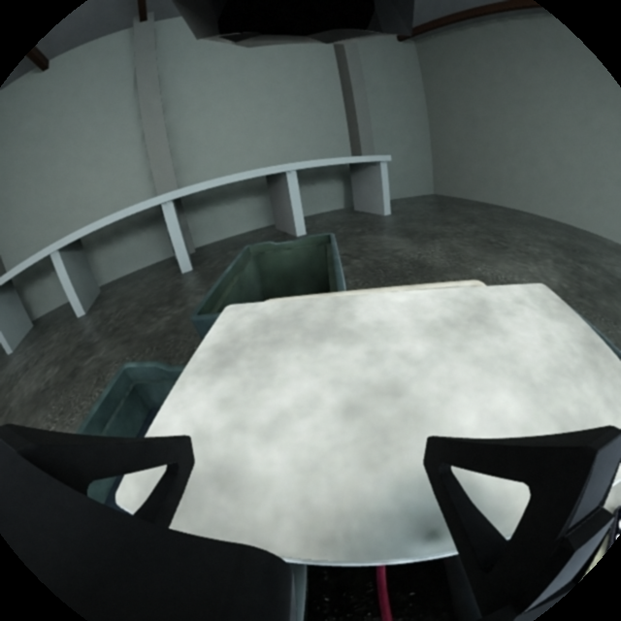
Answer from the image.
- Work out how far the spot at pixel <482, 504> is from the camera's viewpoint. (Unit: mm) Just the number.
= 117
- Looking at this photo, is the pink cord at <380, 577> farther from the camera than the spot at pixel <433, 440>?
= yes
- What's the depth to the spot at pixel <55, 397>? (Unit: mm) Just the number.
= 1001
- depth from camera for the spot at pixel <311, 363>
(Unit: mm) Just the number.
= 276
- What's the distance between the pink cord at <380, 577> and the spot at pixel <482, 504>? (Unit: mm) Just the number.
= 525
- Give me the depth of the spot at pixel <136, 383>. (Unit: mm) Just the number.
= 483
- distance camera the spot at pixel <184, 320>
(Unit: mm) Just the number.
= 1562
